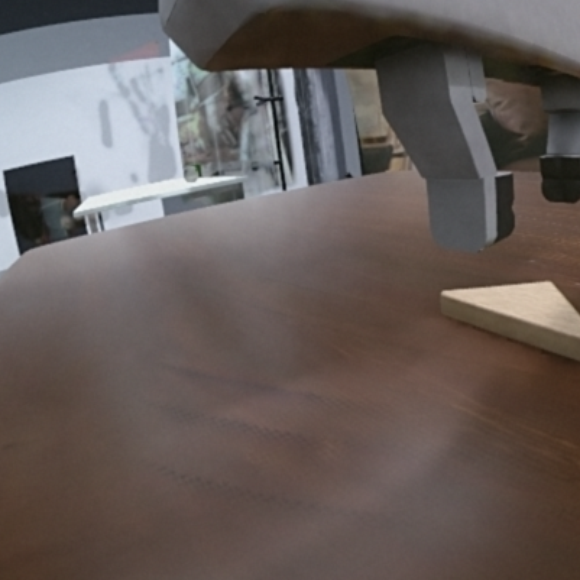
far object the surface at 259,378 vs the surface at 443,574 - The surface at 259,378
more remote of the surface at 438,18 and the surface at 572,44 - The surface at 572,44
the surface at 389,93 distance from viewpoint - 7.4cm
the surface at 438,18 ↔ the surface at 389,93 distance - 2.7cm
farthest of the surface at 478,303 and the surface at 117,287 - The surface at 117,287
